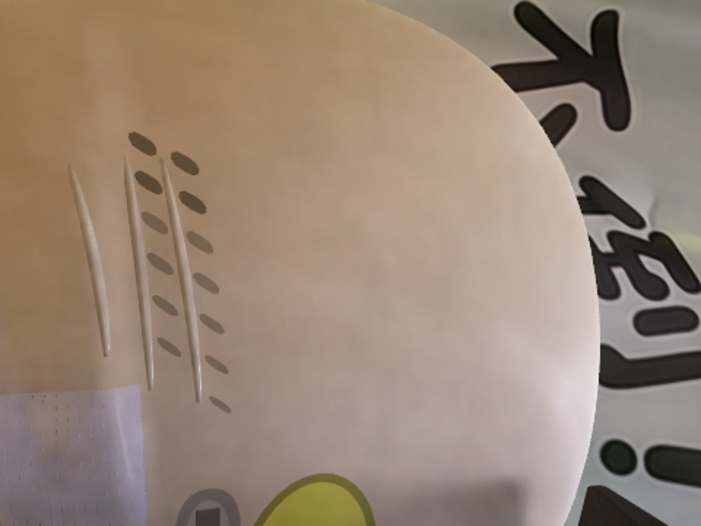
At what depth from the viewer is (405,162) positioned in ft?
0.313

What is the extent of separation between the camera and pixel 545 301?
106mm

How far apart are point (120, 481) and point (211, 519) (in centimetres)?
1.4

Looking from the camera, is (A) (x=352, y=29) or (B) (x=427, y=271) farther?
(A) (x=352, y=29)

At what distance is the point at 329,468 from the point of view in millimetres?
83

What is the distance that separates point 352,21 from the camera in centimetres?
11.5

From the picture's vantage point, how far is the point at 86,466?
0.073 meters

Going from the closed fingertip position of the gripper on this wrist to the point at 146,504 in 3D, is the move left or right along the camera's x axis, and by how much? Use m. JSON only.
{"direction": "left", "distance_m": 0.021}

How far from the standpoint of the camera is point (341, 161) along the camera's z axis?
90 mm

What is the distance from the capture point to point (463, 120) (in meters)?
0.108

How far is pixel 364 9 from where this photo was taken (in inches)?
4.89

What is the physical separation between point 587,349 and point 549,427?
22mm

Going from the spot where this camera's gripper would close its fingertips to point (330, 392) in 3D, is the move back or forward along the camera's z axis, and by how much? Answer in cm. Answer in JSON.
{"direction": "back", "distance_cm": 2.1}

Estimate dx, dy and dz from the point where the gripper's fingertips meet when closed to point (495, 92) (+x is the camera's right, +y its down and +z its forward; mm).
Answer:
(38, -83, 21)

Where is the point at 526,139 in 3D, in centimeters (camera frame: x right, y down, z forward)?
(3.8, -2.7, 12.0)

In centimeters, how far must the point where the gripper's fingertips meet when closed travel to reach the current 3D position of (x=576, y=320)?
6.3

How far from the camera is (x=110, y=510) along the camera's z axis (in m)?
0.074

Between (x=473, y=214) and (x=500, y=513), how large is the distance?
5.4 cm

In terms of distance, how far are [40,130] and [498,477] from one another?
0.091 meters

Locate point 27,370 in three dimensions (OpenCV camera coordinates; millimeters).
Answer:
(-41, 14, 72)

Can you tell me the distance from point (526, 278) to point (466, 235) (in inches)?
0.62

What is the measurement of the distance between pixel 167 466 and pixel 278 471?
15 millimetres

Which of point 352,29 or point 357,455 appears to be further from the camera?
point 352,29

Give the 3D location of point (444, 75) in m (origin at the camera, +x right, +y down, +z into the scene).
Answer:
(0.019, -0.038, 0.114)
